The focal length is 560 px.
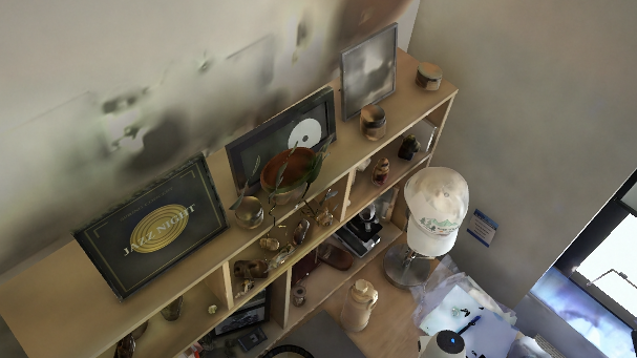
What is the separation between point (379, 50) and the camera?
4.604 ft

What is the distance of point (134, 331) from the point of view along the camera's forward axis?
1336mm

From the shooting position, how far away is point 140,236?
1072mm

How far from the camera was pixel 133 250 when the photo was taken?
1078mm

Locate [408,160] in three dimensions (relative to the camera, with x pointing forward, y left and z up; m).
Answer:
(1.733, -0.277, 0.058)

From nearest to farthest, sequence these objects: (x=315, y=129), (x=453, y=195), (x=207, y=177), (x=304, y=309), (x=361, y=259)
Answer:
1. (x=207, y=177)
2. (x=315, y=129)
3. (x=453, y=195)
4. (x=304, y=309)
5. (x=361, y=259)

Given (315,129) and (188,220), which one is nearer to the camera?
(188,220)

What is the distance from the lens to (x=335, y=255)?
6.698 feet

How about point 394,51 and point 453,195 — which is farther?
point 453,195

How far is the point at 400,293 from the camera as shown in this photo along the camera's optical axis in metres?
2.013

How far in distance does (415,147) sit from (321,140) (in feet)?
1.371

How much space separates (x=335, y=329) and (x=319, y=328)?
53mm

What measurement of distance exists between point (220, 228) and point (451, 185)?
0.670 m

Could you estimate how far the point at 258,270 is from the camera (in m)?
1.467

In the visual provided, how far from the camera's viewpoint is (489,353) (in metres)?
1.876

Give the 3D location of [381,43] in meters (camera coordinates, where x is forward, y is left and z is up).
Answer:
(1.394, -0.156, 0.334)

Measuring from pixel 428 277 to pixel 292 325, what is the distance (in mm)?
534

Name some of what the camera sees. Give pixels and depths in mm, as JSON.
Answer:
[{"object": "poster", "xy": [111, 235], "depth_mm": 1022}, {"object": "cream water bottle", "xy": [356, 320], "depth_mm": 1840}, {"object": "potted plant", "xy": [279, 169], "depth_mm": 1223}, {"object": "white cap", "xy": [429, 208], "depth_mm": 1538}, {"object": "black ornament", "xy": [408, 149], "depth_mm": 1691}]
